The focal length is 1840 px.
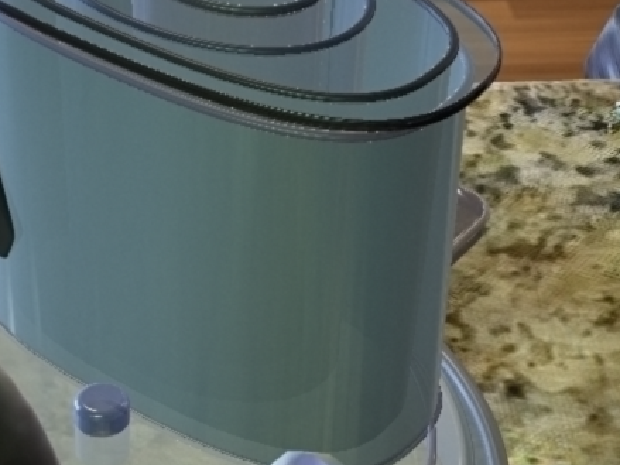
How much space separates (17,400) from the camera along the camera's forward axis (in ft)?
0.64

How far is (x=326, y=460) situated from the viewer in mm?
96

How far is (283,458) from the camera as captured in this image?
10.3 centimetres

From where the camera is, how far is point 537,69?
2.42 m
